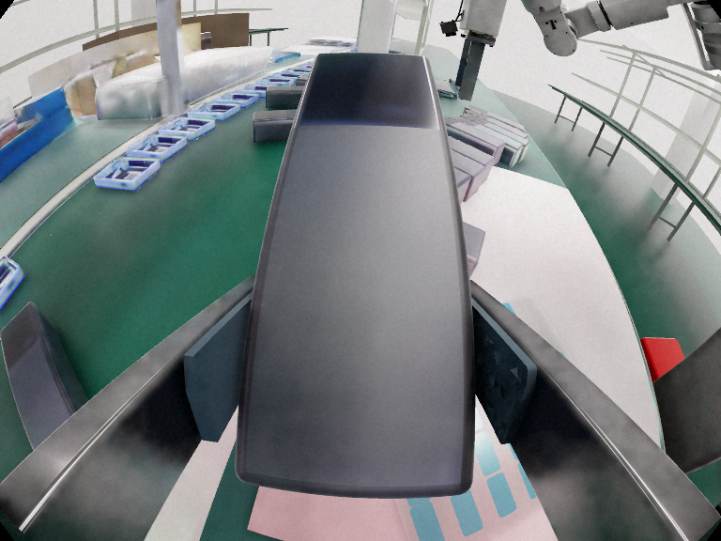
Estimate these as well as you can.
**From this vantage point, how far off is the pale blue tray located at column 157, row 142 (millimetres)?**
463 mm.

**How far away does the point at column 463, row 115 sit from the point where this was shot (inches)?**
23.2 in.

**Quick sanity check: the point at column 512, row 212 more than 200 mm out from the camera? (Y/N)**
Y.

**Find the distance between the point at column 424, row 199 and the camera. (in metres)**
0.078 m.

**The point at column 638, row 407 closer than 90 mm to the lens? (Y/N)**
N.

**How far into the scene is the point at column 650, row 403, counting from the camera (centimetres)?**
20.0 cm.

